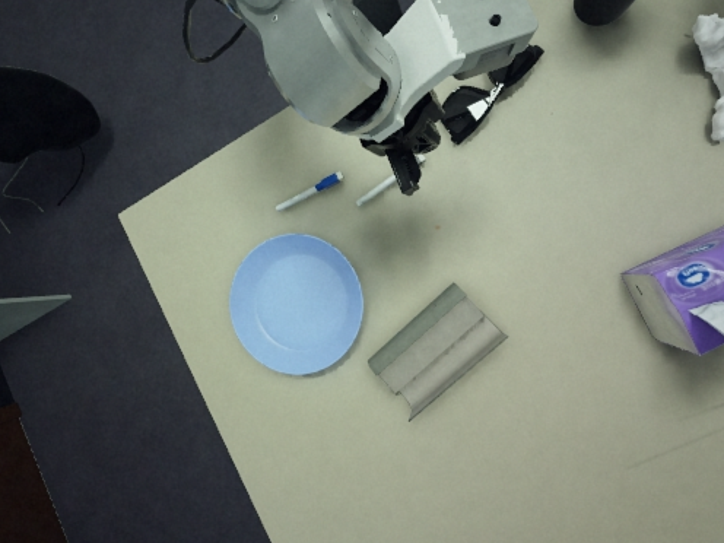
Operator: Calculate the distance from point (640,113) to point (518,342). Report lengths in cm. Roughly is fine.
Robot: 30 cm
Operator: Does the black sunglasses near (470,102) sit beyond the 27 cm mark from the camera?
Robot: yes
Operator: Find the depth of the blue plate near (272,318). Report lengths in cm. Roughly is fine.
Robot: 49 cm
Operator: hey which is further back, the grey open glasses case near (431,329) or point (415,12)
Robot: the grey open glasses case near (431,329)
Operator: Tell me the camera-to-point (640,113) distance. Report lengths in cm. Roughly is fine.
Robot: 41 cm
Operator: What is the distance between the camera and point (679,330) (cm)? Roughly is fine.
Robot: 36 cm
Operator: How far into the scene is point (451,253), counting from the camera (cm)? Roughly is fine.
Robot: 45 cm
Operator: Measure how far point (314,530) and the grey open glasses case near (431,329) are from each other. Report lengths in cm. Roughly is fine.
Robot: 33 cm
